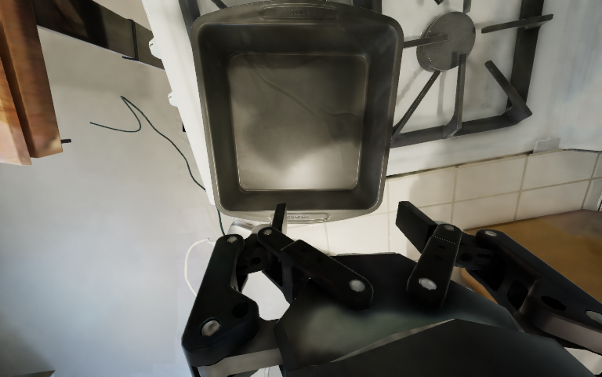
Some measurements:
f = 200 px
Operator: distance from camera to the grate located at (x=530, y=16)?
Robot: approximately 270 millimeters
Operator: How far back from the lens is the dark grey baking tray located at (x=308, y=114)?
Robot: approximately 273 millimeters
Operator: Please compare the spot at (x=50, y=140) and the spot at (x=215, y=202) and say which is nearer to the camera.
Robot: the spot at (x=215, y=202)
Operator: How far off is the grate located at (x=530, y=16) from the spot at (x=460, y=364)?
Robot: approximately 446 millimeters
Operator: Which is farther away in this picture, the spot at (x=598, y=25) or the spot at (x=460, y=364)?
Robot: the spot at (x=598, y=25)
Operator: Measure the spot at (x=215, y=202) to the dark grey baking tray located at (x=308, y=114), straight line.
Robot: approximately 167 millimeters
